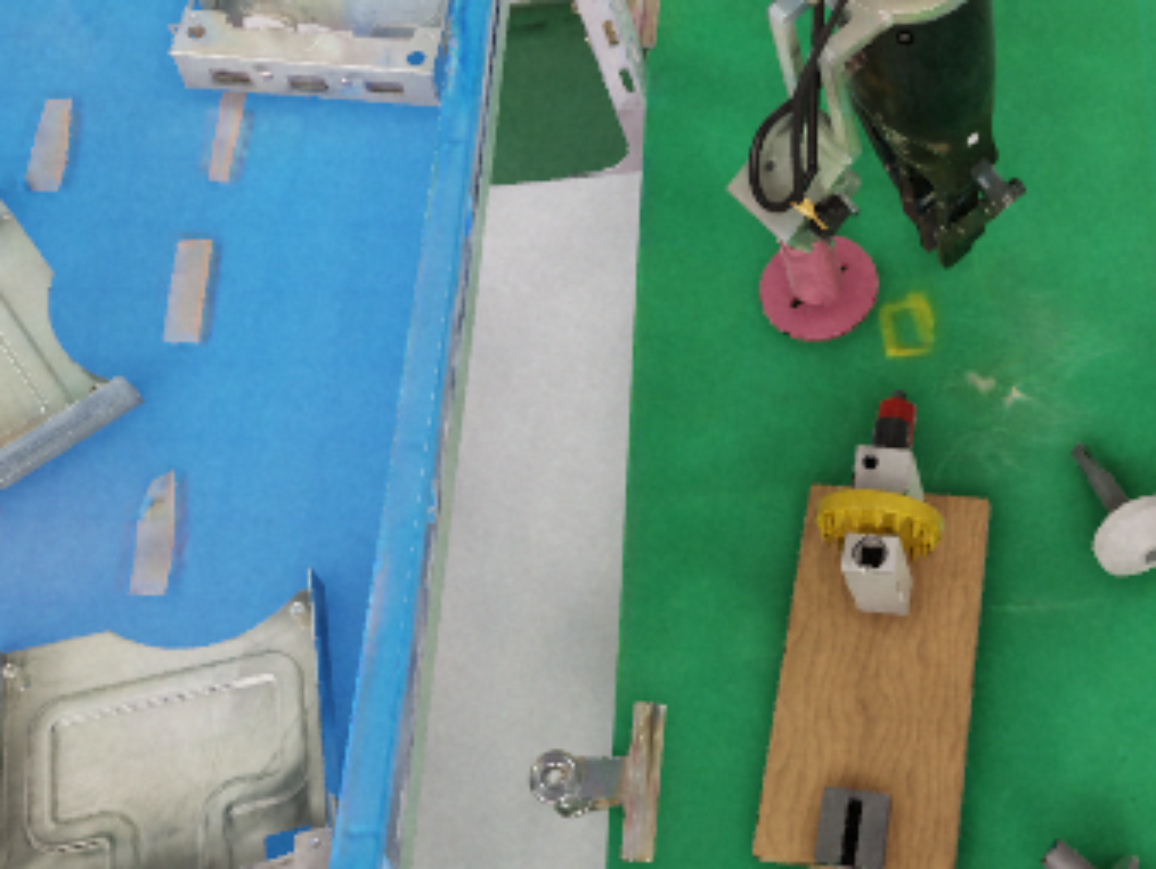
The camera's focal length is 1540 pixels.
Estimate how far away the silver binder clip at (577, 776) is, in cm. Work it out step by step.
Physical size ≈ 6.5 cm
Endpoints: (530, 773), (659, 783)
Size in the image = √((659 − 530)² + (783 − 773)²) = 129 px
Distance from the camera = focal length × physical size ÷ size in the image = 1540 × 6.5 ÷ 129 = 77.6 cm
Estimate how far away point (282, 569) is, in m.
0.56
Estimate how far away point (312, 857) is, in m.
0.49
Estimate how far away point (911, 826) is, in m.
0.73
